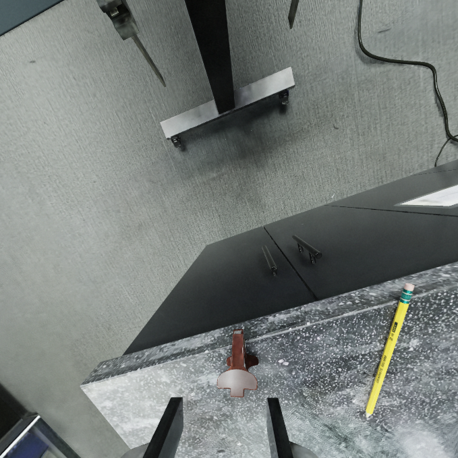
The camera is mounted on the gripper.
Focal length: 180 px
Hey, is the spot at (386, 326) within 4 inches of your fingertips right now? Reply YES or NO.
Answer:
NO
vertical gripper-frame offset to the spot at (353, 455), in inches? Round it.
Answer:
down 8 inches
My fingers vs the yellow pencil at pixel (377, 389): how far apart, left to right, in inches? Round it.
Answer:
right 7 inches
Verify: TCP axis passes within 0.4 inches of the reddish-brown staple remover at pixel (248, 380). Reply YES or NO.
Answer:
NO
If you want to line up with the spot at (353, 455), is it a left or a right move?
Answer:
right
If the end effector travels 4.8 inches straight along where it's pointed, does it stop short of the yellow pencil at pixel (377, 389)? Reply YES or NO.
Answer:
NO
L/R offset to the spot at (340, 382) from the tips, in inches? Round it.
Answer:
right 5 inches
Quick one: depth of the reddish-brown staple remover at pixel (248, 380), in inches? Round it.
Answer:
7 inches
